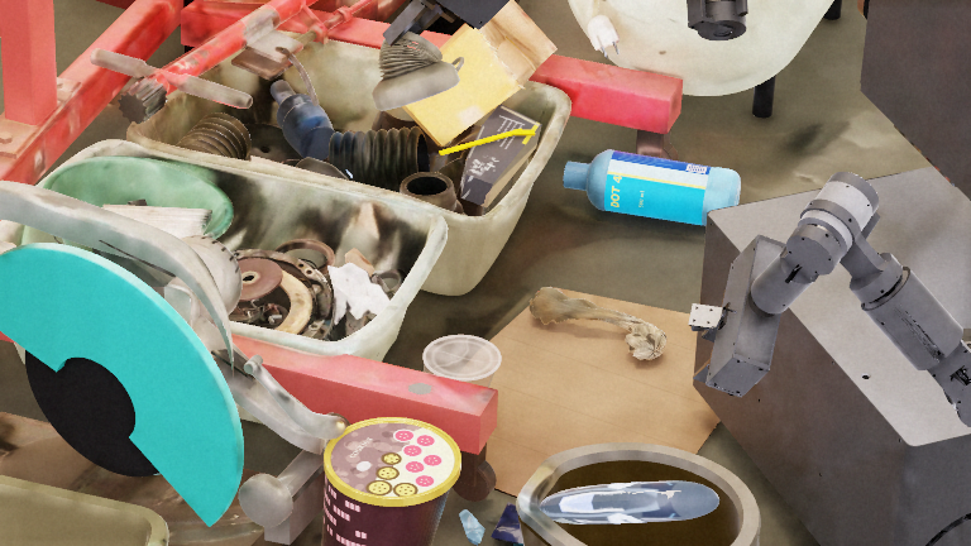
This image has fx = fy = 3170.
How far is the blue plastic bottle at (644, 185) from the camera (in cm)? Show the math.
True size ≈ 22.5 cm
Edges: (585, 176), (738, 201)
Size in pixels = √((738 − 585)² + (201 − 176)²) = 155 px
Distance from the camera = focal length × true size ÷ size in pixels = 3170 × 22.5 ÷ 155 = 460.2 cm
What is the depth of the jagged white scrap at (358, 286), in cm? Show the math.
True size ≈ 7.2 cm
Edges: (356, 265), (363, 315)
Size in pixels = √((363 − 356)² + (315 − 265)²) = 50 px
Distance from the camera = focal length × true size ÷ size in pixels = 3170 × 7.2 ÷ 50 = 456.5 cm
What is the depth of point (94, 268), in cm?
369.3
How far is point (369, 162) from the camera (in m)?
4.53
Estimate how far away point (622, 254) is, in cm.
454.2
